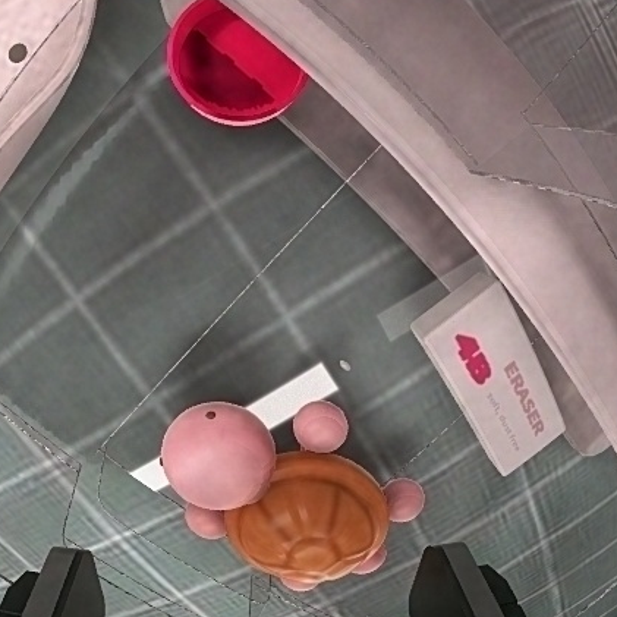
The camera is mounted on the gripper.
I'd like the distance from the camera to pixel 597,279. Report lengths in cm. Approx. 7.1 centimetres.
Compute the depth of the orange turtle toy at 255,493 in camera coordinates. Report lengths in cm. Approx. 11.7 centimetres.
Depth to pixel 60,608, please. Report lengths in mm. Approx. 58 millimetres.
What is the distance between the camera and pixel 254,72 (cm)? Approx. 10.6 centimetres.
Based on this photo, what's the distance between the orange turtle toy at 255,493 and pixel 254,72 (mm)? Approx. 104 millimetres.
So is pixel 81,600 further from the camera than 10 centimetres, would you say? No.
